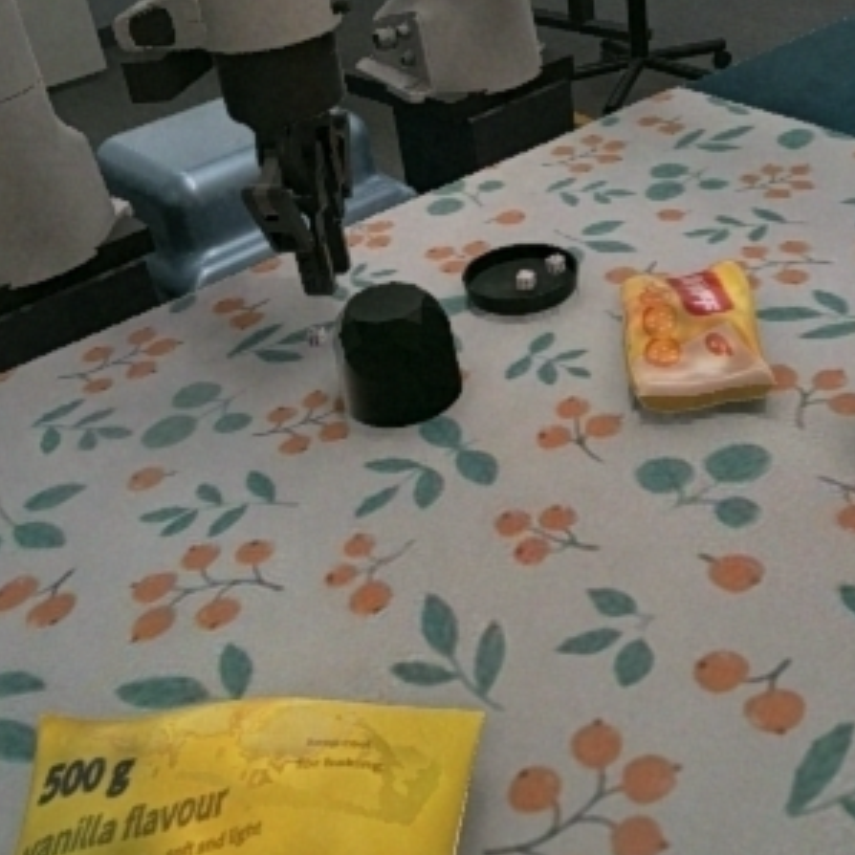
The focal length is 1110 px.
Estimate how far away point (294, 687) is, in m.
0.506
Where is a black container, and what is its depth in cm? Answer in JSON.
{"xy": [403, 385], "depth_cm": 65.8}
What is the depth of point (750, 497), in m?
0.579
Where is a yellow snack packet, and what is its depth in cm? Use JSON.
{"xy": [712, 311], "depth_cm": 69.0}
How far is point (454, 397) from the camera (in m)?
0.686
